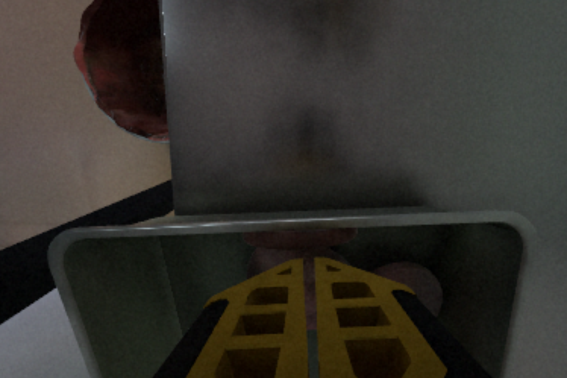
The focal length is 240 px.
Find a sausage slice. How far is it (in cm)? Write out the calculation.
Pixel: (329, 236)
Edge pixels: (245, 242), (354, 237)
Apparent span = sqrt((354 - 245)^2 + (242 - 237)^2) = 109 px
Actual span ≈ 4.8 cm
Distance = focal length * actual span / apparent span = 240 * 4.8 / 109 = 10.6 cm
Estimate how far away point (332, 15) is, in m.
0.129
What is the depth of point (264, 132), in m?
0.144
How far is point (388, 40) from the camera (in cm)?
13.3
